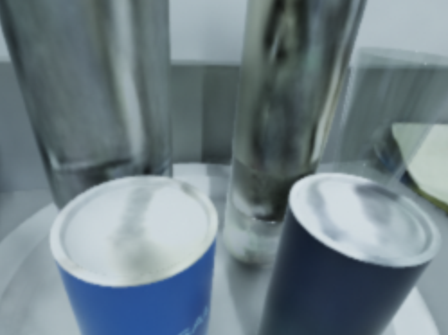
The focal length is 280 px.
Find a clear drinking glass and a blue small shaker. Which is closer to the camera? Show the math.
Clear drinking glass: pixel (393, 99), depth ~ 19.9 cm
Blue small shaker: pixel (128, 236), depth ~ 7.1 cm
Depths: 7.1 < 19.9
Answer: blue small shaker
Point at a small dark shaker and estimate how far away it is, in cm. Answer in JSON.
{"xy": [367, 265], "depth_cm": 6.7}
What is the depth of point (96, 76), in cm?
7.8
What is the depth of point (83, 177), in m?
0.094
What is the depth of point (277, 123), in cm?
12.7
